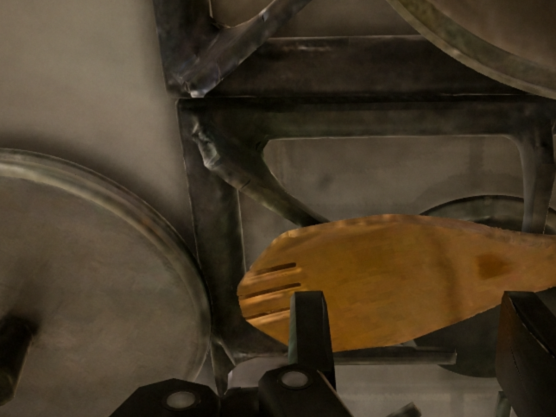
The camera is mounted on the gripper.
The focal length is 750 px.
The camera sees the burner grate at x=210, y=72 at a depth of 246 mm.
The point at x=159, y=184 lies at roughly 305 mm from the camera.
The point at x=162, y=268 has a depth from the camera of 299 mm.
